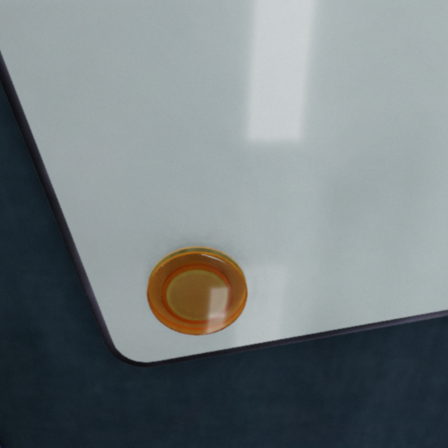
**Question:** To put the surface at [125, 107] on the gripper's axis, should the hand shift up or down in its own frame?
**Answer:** up

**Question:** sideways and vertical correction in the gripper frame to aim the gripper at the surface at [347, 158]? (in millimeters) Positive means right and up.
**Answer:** (+35, +30)

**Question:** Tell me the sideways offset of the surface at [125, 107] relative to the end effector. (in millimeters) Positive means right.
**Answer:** -23

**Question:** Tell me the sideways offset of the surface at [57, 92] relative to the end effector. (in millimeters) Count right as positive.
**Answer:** -40

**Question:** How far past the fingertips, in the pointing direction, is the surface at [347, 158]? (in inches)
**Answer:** 2.4

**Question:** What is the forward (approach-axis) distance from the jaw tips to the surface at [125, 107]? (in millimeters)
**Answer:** 60

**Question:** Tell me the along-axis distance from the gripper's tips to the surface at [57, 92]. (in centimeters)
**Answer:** 6.0

